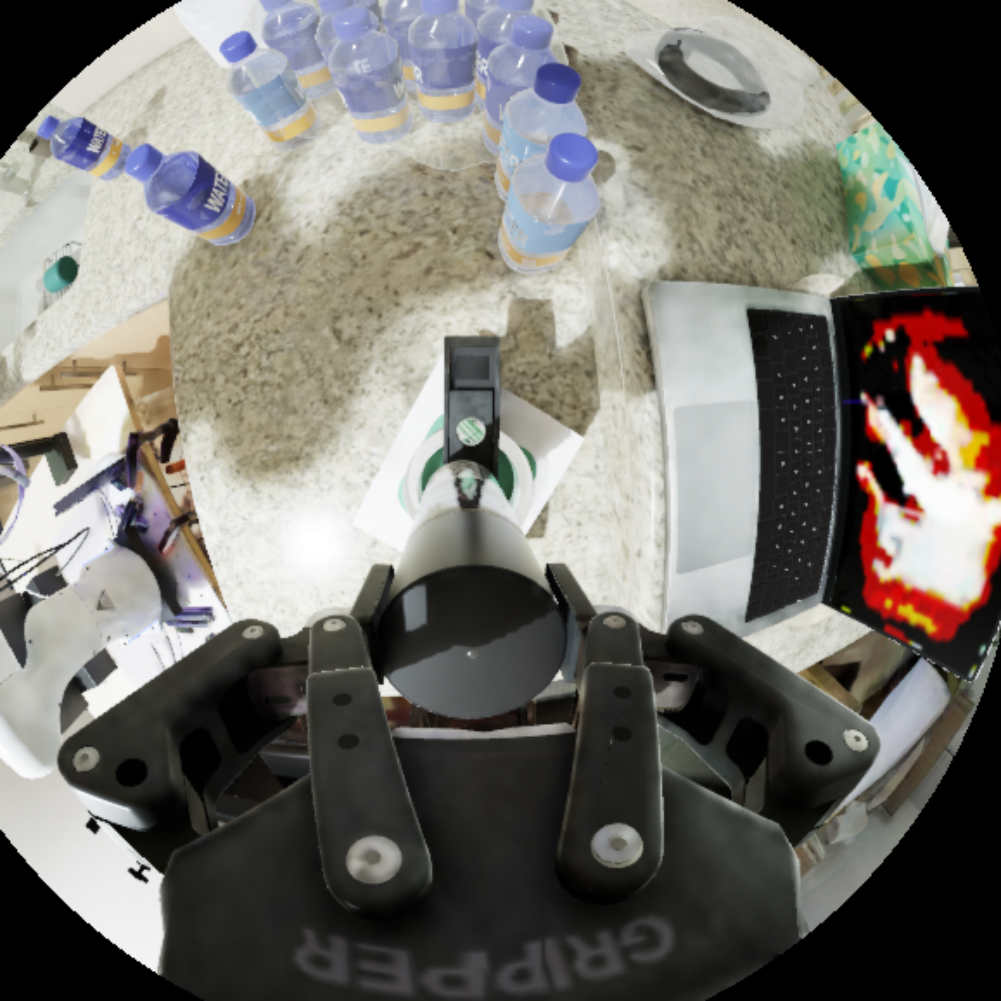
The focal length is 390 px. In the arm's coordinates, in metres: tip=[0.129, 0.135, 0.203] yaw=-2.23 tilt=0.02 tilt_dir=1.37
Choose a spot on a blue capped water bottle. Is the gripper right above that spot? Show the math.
Blue capped water bottle: pixel (561, 213)
Spot straight below the gripper: (465, 496)
Offset right in the image ≈ 0.064 m
Offset up in the image ≈ 0.195 m
Image right, in the arm's axes = (cos(yaw), sin(yaw)) = (cos(-2.23), sin(-2.23)) = (-0.612, -0.790)
Image up, in the arm's axes = (-sin(yaw), cos(yaw)) = (0.790, -0.612)
Move = offset right × image right + offset up × image up = 0.064 × (-0.612, -0.790) + 0.195 × (0.790, -0.612) = (0.115, -0.170) m
Goal = tip + move = (0.129, 0.135) + (0.115, -0.170) = (0.244, -0.035) m
Distance to move = √(0.115² + (-0.170)²) = 0.205 m
Lined up (within 0.02 m)? 0.205 ≥ 0.02, so no
